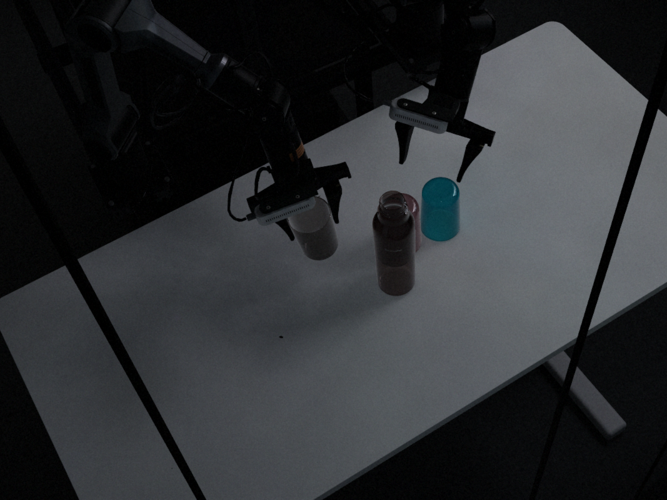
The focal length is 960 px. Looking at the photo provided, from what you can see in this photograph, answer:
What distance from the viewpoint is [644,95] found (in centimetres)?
279.5

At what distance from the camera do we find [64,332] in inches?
63.24

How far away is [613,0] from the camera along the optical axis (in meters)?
3.031

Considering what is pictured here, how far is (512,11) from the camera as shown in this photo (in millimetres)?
3037

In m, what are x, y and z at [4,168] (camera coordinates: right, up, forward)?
(-0.959, 0.238, 2.827)

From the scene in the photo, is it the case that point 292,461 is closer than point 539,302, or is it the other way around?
point 292,461

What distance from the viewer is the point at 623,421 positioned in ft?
7.199

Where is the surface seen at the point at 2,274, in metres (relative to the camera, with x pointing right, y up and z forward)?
(-0.893, -0.065, 2.612)

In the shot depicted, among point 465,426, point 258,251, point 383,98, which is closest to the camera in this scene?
point 258,251

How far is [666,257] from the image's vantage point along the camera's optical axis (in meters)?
1.596

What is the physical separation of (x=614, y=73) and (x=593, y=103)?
0.090 meters

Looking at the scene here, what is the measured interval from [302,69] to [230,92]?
528 mm

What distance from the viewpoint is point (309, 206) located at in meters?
1.405

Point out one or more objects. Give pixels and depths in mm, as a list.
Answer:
- brown bottle (390, 268): 1521 mm
- teal clear cup (446, 193): 1579 mm

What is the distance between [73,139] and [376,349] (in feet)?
5.400

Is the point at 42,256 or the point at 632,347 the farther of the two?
the point at 42,256

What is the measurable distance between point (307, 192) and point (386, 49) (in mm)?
602

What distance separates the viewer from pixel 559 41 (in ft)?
6.231
